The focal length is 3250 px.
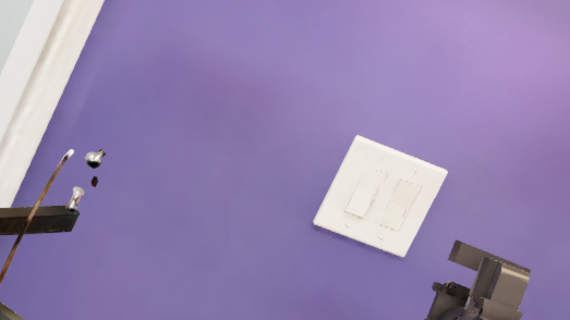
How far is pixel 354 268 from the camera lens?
4.01 m

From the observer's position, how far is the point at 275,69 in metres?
3.89

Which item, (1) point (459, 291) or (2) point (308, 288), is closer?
(1) point (459, 291)

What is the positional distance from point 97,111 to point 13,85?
0.408 ft

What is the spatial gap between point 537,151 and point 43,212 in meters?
0.72

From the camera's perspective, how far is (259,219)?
3964 millimetres

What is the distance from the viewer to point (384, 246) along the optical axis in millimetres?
3995

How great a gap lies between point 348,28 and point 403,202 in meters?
0.24

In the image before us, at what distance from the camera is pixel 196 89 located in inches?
153.06

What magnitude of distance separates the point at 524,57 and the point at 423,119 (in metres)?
0.14

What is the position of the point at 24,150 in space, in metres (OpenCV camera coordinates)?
(-0.310, -0.011, 3.874)

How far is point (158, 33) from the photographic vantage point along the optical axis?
3853 mm

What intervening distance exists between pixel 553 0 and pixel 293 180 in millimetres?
382

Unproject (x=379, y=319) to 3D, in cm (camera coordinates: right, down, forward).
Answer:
(11.8, 19.8, 403.8)

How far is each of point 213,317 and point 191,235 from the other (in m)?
0.12

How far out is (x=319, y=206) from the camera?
3968 mm

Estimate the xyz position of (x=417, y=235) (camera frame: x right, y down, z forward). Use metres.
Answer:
(0.164, 0.093, 4.002)

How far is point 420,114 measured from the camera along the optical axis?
3.94 metres

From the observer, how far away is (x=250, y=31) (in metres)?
3.87
